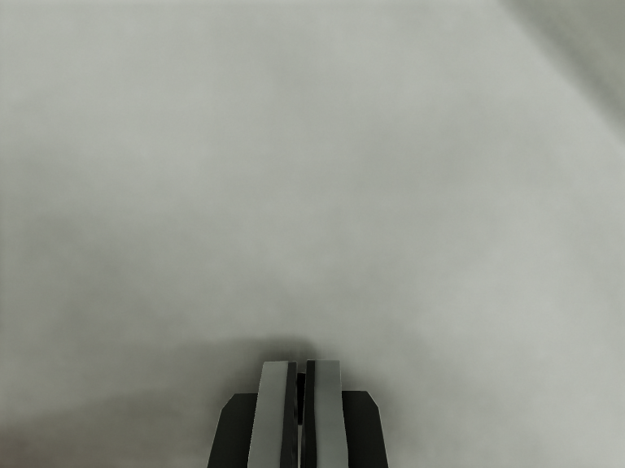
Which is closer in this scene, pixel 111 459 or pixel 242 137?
pixel 242 137

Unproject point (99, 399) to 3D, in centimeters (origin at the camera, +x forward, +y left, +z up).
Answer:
(14.8, 4.8, -3.8)

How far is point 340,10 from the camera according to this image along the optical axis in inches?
4.63

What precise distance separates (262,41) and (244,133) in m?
0.018

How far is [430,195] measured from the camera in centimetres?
13.0

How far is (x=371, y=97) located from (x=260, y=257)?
40mm

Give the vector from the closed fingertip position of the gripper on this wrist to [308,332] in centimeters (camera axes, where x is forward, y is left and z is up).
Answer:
(0.7, -0.1, 1.2)

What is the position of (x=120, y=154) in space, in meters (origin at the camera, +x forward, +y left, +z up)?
(0.128, 0.038, 0.016)

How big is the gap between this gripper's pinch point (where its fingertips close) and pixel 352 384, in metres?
0.016

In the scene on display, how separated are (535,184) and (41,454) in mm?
127

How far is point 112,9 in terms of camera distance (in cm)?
11.8

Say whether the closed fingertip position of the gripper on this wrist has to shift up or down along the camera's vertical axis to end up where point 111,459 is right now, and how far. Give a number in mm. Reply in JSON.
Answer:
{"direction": "down", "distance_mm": 20}

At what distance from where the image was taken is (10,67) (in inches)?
4.79

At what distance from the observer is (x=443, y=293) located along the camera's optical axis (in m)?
0.138

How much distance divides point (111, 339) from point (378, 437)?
0.210 feet

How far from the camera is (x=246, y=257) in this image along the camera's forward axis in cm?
13.5

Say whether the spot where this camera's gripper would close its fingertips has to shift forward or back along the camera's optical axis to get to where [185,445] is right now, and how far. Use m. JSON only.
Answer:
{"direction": "forward", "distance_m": 0.018}

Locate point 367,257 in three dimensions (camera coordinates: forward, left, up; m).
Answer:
(0.135, -0.011, -0.005)

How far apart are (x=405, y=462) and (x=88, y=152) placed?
0.327 ft

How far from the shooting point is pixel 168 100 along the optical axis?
0.406ft

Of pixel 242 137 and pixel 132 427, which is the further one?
pixel 132 427

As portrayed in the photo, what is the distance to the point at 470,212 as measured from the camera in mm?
131

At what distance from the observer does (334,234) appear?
133 mm

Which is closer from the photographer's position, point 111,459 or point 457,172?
point 457,172
